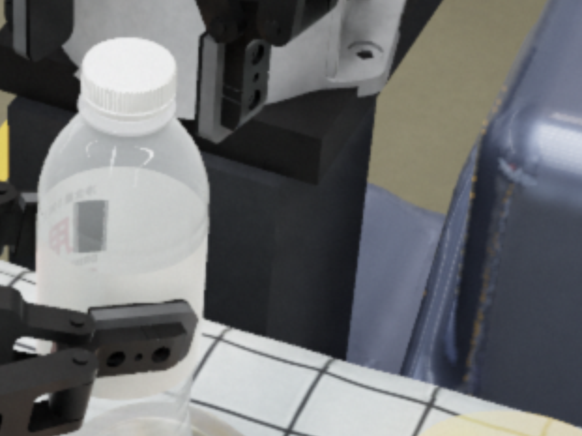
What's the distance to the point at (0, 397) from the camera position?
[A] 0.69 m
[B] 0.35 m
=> [A]
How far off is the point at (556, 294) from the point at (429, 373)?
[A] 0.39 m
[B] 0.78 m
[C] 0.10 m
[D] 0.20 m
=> [C]
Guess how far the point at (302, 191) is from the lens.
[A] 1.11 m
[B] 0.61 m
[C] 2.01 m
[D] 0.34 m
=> [A]
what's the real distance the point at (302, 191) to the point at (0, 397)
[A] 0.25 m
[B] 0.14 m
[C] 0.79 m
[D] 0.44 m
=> [D]
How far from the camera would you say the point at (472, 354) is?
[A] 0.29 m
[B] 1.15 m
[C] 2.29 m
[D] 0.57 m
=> [B]
